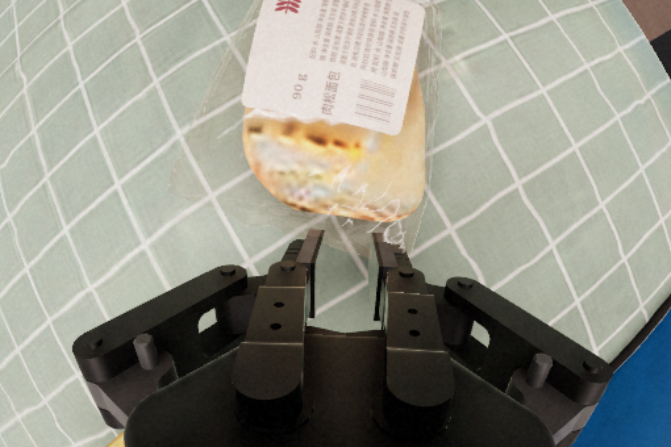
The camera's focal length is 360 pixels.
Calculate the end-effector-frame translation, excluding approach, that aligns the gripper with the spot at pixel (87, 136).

15.5 centimetres to the left and 5.9 centimetres up

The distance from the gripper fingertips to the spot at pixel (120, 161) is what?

~13.9 centimetres

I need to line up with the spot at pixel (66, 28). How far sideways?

19.7 centimetres to the left

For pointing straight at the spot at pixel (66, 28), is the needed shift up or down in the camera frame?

up

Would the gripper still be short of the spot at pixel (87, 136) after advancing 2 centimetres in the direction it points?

yes

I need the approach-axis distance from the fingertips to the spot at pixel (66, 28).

~6.7 centimetres

